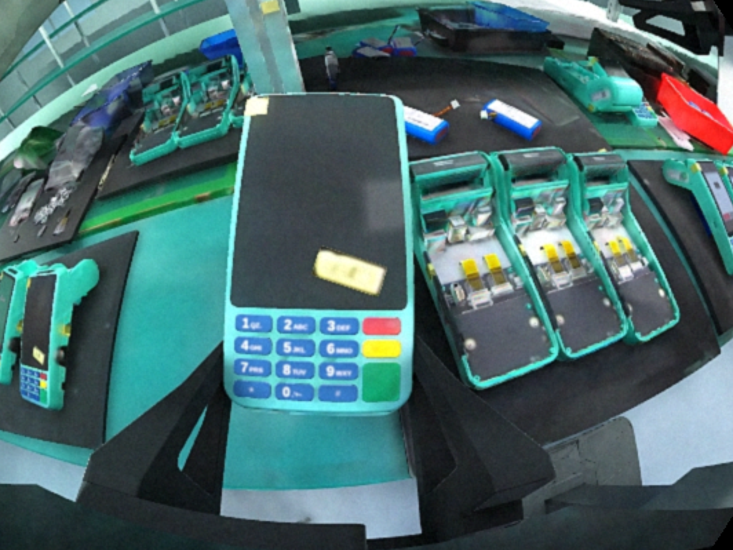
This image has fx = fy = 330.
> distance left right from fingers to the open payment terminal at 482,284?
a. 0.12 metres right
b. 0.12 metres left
a.
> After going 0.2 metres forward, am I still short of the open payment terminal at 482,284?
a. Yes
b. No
b.
